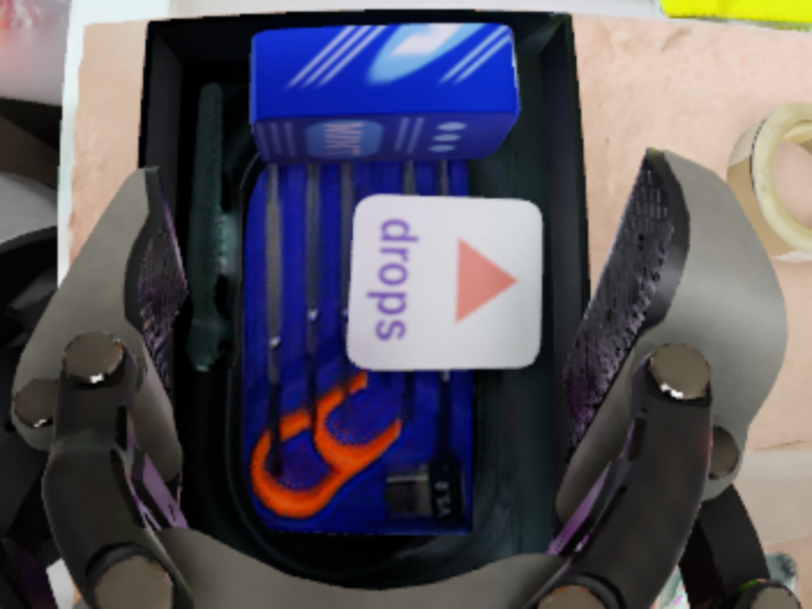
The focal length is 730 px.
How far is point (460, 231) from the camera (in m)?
0.193
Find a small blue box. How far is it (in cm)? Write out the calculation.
Position in the image: (469, 102)
Endpoints: (251, 97), (518, 89)
Size in the image = sqrt((518 - 251)**2 + (97 - 89)**2) = 267 px
Actual size ~ 6.6 cm
Distance from the camera = focal length * actual size / size in the image = 730 * 6.6 / 267 = 18.0 cm
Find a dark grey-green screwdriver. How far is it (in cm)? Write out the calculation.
Position in the image: (220, 271)
Endpoints: (212, 371), (218, 85)
Size in the image = sqrt((218 - 212)**2 + (371 - 85)**2) = 286 px
Actual size ~ 8.3 cm
Distance from the camera = focal length * actual size / size in the image = 730 * 8.3 / 286 = 21.2 cm
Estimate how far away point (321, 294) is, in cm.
21.0
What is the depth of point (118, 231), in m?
0.111
